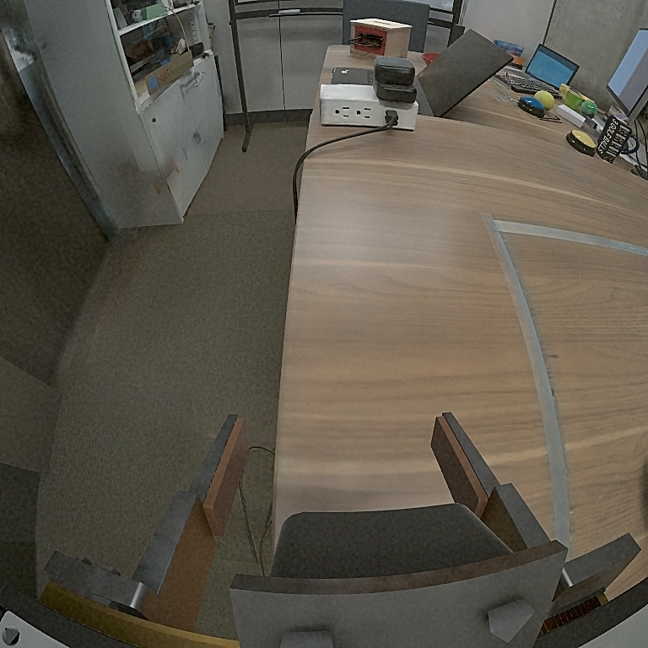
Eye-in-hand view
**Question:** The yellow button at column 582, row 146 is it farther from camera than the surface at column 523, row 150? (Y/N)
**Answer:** Y.

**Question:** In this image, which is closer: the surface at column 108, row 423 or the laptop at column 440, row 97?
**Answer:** The laptop at column 440, row 97.

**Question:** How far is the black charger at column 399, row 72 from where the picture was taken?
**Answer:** 33.7 cm.

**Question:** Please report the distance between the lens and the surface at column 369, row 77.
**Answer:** 64.8 cm.

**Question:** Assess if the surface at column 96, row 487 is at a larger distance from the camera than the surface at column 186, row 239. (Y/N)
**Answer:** N.

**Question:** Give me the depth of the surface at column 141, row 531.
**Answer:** 85.4 cm.

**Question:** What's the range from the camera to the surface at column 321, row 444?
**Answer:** 21.4 cm.

